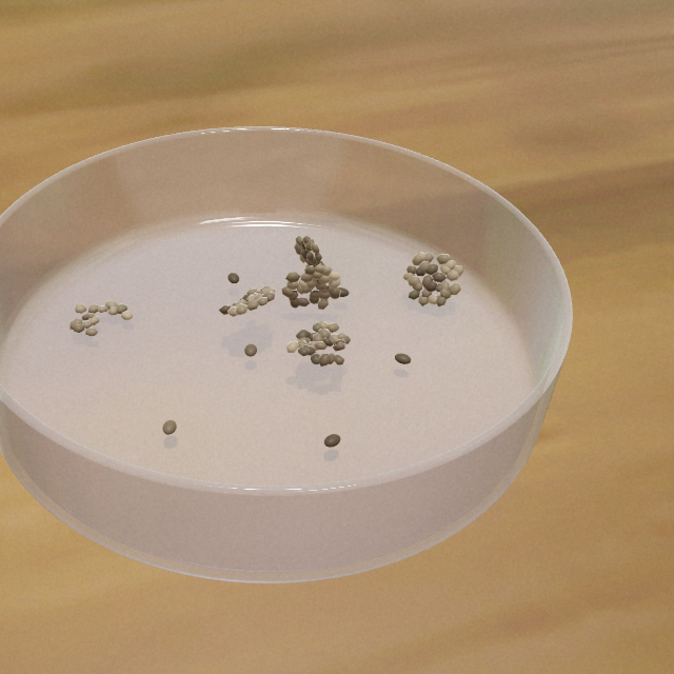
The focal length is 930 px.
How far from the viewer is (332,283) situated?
15.8cm

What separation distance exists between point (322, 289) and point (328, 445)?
0.110 feet

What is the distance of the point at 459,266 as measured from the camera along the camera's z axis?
163 millimetres

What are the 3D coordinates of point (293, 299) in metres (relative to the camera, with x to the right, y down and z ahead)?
(-0.007, -0.006, 0.159)

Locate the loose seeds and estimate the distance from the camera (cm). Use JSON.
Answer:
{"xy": [322, 330], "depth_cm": 14.8}

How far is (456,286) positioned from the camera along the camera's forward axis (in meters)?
0.162

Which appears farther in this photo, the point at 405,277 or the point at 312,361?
the point at 405,277

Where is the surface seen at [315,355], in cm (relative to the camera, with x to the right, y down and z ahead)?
(-0.3, 0.3, 14.5)

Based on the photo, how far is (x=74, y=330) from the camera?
0.152m

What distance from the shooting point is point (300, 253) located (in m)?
0.165

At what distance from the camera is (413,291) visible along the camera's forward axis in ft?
0.539

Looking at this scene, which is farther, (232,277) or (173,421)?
(232,277)

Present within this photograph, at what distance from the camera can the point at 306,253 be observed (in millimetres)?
164

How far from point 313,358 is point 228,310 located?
1.7cm

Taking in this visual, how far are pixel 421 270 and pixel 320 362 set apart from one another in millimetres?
31

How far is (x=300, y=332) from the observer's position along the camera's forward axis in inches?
5.80
